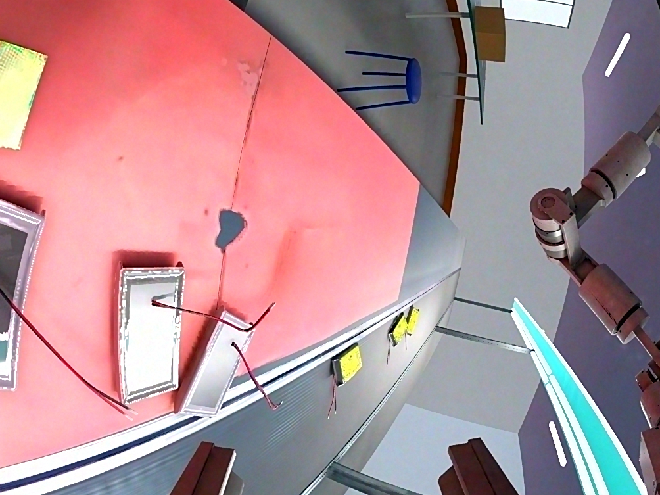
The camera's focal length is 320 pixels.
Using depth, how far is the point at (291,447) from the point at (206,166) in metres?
0.520m

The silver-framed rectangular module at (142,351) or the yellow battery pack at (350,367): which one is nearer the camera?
The silver-framed rectangular module

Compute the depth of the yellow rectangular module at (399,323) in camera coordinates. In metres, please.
0.992m

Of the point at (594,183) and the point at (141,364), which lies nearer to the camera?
The point at (141,364)

